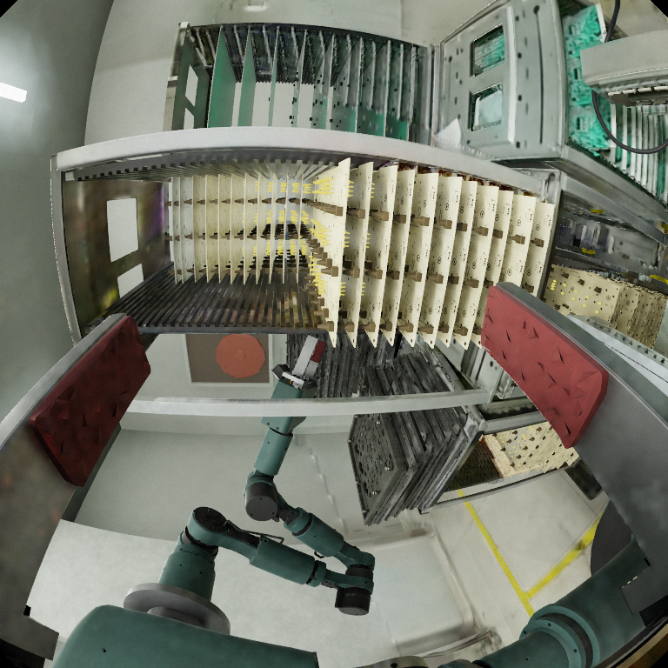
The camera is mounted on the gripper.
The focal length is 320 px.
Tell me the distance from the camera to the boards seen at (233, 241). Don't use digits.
forty-four centimetres
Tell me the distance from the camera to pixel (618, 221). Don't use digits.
fifty-seven centimetres
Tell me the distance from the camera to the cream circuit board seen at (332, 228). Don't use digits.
thirty centimetres
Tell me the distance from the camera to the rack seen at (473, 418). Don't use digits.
forty-seven centimetres
